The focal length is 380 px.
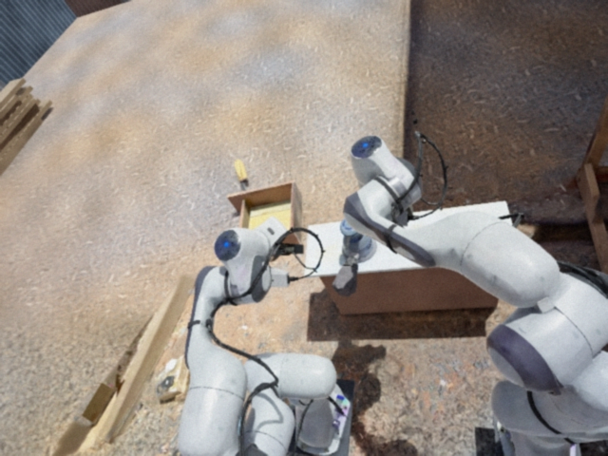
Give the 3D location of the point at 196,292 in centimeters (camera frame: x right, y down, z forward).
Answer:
(-25.1, 14.9, 88.2)

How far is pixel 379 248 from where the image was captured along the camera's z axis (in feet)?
4.277

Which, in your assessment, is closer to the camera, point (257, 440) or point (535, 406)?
point (535, 406)

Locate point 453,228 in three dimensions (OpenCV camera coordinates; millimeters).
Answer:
(249, 1, 630)

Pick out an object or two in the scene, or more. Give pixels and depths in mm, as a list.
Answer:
- plank (141, 368): 1763 mm
- wooden offcut (181, 377): 1626 mm

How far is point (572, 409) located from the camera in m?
0.588

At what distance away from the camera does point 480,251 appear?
1.910 ft

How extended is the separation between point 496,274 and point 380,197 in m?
0.289

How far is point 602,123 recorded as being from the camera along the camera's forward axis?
1353 mm

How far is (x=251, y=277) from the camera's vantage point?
0.850m

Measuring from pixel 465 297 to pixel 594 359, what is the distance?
2.841ft

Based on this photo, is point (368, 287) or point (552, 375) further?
point (368, 287)

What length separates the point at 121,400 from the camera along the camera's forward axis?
170.0cm

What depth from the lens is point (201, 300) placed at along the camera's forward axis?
0.869 meters

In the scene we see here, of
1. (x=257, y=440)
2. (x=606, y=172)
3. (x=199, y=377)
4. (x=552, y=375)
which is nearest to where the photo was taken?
(x=552, y=375)

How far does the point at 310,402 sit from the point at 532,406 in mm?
485

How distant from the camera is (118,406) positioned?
66.48 inches

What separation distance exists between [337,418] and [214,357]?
0.648 metres
